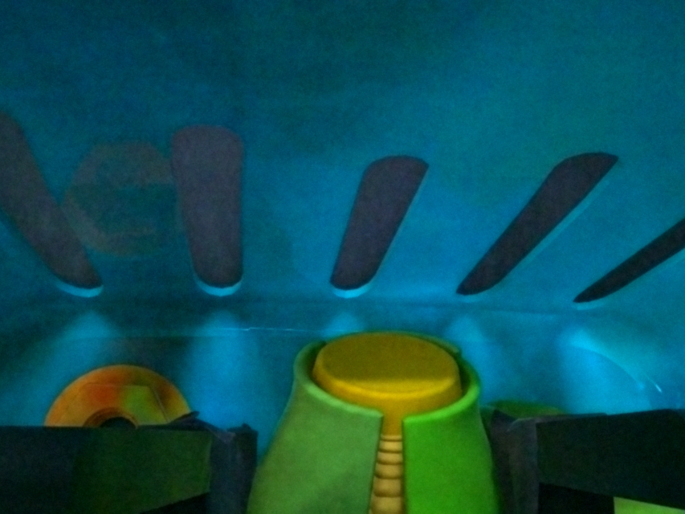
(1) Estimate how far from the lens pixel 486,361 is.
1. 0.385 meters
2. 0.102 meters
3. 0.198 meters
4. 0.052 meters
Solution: 3
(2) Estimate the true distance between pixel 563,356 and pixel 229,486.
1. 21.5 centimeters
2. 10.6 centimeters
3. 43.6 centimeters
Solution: 2
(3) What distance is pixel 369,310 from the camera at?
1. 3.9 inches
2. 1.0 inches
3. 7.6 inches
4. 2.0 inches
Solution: 3
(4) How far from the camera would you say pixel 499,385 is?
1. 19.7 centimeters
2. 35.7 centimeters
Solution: 1
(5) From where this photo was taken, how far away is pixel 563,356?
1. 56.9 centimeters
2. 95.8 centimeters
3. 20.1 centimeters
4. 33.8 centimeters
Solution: 3
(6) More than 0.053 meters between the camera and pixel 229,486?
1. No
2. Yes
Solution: 2
